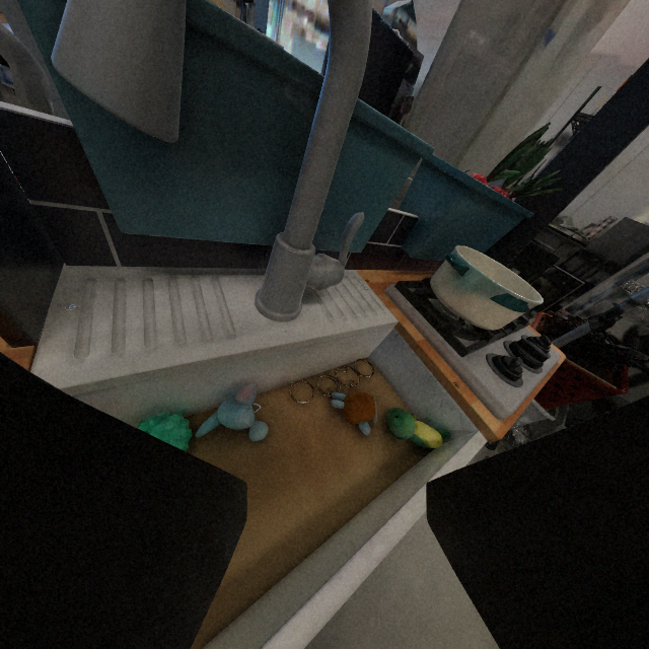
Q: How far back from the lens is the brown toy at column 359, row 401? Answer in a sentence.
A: Measured from the camera, the brown toy at column 359, row 401 is 25.7 cm away.
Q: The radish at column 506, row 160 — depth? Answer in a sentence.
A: The radish at column 506, row 160 is at a depth of 28.5 cm.
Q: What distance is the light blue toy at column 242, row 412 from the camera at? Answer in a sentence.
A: The light blue toy at column 242, row 412 is at a depth of 21.1 cm.
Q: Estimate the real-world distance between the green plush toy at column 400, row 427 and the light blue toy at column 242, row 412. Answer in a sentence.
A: From the green plush toy at column 400, row 427 to the light blue toy at column 242, row 412 it is 17.8 cm.
